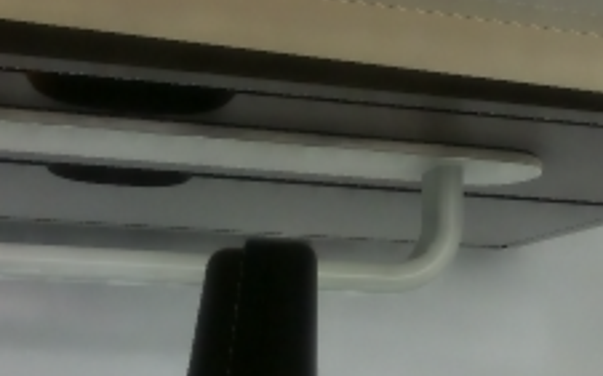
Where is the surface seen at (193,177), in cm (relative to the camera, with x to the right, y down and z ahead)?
(-3.1, -0.3, 26.0)

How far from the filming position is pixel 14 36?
0.533 ft

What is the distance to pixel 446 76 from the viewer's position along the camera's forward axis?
0.589 feet

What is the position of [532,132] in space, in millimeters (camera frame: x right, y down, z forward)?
(51, -13, 202)

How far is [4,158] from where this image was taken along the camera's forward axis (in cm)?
24.9

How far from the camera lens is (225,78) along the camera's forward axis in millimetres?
172

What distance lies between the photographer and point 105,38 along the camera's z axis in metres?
0.166

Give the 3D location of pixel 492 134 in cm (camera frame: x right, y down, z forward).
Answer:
(4.3, -1.2, 20.5)

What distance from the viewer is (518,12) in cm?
14.3

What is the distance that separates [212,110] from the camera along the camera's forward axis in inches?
7.61

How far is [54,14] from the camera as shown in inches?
6.07

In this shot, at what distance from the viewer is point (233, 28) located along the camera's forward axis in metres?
0.156
